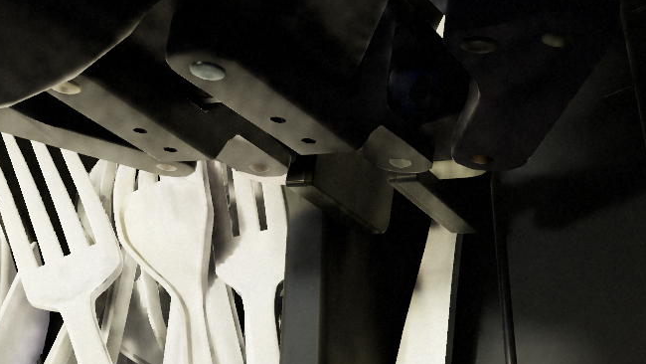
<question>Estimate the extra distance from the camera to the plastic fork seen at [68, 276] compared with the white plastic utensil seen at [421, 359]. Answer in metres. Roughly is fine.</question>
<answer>0.04 m</answer>
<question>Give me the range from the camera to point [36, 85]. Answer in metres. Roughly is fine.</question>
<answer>0.12 m</answer>
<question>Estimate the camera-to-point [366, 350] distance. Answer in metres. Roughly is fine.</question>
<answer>0.23 m</answer>
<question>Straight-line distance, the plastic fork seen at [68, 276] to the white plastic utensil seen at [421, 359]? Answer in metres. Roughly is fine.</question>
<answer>0.10 m</answer>
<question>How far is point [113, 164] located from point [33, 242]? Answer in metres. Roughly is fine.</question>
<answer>0.03 m</answer>
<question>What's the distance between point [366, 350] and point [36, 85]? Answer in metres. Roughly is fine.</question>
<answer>0.13 m</answer>
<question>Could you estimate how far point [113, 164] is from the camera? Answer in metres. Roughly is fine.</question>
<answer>0.29 m</answer>
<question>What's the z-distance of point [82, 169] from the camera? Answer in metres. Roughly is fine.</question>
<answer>0.29 m</answer>
